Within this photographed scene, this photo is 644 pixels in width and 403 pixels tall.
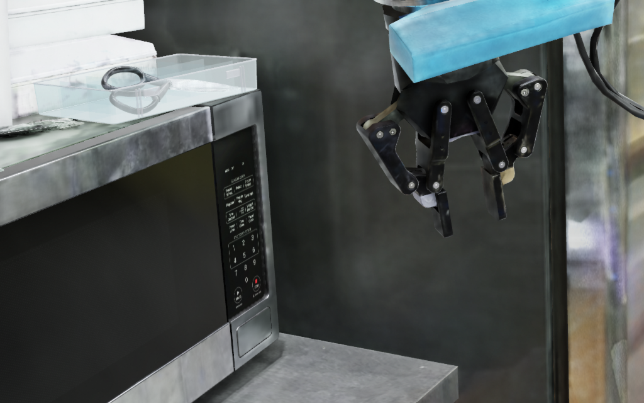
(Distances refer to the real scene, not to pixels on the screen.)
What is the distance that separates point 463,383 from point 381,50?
1.241 feet

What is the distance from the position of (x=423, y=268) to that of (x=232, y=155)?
0.247 metres

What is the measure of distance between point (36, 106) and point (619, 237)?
0.597 metres

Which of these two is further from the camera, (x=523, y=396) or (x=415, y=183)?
(x=523, y=396)

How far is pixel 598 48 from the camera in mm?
1054

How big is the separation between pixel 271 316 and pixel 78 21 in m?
0.385

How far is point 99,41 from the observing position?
1182mm

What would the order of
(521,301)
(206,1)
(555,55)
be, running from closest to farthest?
1. (555,55)
2. (521,301)
3. (206,1)

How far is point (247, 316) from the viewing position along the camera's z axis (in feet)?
3.978

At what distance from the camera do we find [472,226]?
1181 millimetres

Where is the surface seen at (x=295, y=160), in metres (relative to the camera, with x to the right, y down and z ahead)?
(-0.030, -0.047, 1.291)

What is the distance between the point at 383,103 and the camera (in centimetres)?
120.3

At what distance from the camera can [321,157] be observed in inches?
49.97

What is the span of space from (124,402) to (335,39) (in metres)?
0.452

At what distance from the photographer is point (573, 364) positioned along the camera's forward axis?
3.802 ft

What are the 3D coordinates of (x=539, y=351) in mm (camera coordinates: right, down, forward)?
(229, 157, 1175)

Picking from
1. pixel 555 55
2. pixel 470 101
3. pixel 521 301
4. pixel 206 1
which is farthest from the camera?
pixel 206 1

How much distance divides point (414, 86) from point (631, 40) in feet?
1.262

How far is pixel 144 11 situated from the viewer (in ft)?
4.464

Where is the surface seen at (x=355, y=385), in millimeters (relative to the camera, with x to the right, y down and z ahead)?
(36, 197, 1202)

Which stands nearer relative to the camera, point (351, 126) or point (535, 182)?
point (535, 182)

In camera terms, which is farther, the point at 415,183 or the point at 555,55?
the point at 555,55

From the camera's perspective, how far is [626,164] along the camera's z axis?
1085 mm
